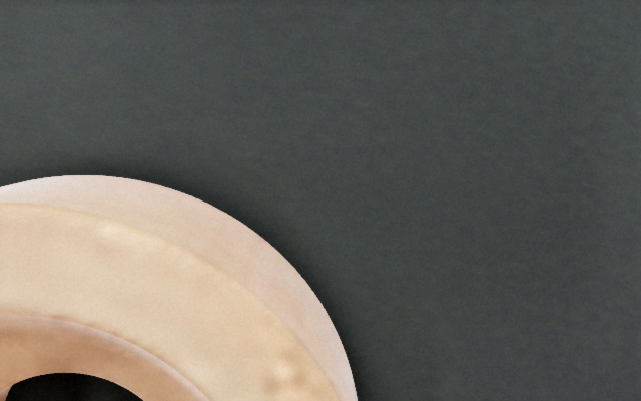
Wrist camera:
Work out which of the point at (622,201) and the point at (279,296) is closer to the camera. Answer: The point at (279,296).
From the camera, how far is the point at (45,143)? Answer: 9.5 cm.
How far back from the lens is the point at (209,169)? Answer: 9.6 cm.
